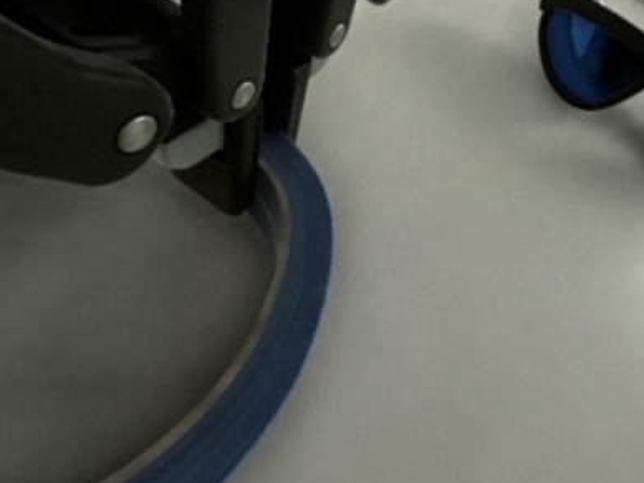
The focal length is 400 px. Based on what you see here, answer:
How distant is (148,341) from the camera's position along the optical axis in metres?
0.095

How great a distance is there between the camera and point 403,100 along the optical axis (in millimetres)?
145

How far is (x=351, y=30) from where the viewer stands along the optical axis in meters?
0.160

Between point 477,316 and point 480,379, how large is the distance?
0.016 m

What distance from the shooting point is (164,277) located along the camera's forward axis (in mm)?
101

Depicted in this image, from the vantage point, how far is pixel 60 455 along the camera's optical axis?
8.5 cm

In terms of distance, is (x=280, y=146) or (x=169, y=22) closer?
(x=169, y=22)

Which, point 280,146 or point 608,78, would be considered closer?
point 280,146

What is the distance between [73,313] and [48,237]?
2.0 cm

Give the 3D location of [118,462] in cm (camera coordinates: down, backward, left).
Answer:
(3.8, -8.5, 3.5)

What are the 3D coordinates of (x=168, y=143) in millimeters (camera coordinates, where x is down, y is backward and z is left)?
(-16, -63, 22)

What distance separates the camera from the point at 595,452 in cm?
9.7

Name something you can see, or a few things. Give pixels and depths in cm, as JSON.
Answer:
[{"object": "black sunglasses", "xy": [576, 68], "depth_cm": 15.5}]

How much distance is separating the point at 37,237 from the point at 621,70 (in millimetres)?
207

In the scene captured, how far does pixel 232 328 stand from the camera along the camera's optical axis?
9.8 cm

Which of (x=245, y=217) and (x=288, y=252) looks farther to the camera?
(x=245, y=217)

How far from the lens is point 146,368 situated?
92 mm

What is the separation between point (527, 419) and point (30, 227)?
0.125m
